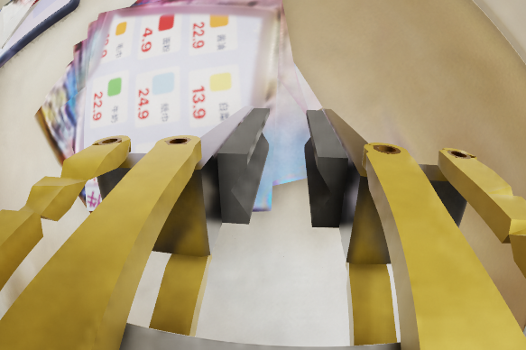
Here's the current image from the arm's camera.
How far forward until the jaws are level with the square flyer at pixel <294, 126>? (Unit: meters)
0.025 meters in the pointing direction.
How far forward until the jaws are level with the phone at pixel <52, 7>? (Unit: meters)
0.061 meters in the pointing direction.
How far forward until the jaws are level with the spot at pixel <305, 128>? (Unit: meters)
0.024 meters in the pointing direction.
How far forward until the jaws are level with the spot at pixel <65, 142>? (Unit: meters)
0.020 meters in the pointing direction.
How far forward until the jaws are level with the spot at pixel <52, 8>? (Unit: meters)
0.061 meters in the pointing direction.
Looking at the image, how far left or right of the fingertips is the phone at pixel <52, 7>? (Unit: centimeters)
19.8 centimeters left, approximately.
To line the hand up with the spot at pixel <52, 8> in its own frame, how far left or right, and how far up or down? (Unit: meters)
Shift 0.198 meters left and 0.101 meters up.
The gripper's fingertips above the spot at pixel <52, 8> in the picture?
No.
